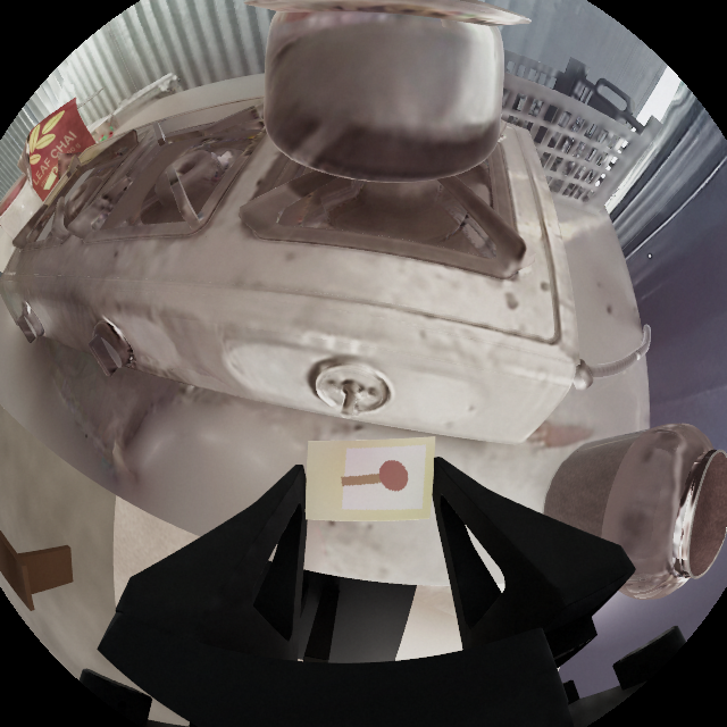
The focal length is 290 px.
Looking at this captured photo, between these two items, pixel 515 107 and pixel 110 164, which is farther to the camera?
pixel 515 107

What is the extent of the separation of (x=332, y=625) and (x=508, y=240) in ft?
2.63

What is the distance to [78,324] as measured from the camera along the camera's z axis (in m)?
0.20

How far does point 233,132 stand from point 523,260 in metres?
0.34

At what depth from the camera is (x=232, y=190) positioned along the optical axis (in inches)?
7.82

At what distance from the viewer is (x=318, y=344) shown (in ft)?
0.56

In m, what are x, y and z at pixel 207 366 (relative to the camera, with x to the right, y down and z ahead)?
(-0.119, 0.002, 0.203)

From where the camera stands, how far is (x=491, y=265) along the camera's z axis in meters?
0.17

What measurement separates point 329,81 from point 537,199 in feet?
0.67

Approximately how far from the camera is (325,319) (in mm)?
166

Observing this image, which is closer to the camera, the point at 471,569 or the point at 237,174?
the point at 471,569

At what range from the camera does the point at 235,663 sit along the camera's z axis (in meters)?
0.02

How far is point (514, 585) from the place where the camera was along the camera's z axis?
0.04 metres

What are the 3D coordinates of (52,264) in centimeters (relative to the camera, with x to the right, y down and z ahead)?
(-36.3, -11.6, 18.9)

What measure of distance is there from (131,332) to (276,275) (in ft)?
0.47

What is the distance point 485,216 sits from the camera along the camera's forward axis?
0.16 m

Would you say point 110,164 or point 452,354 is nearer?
point 452,354
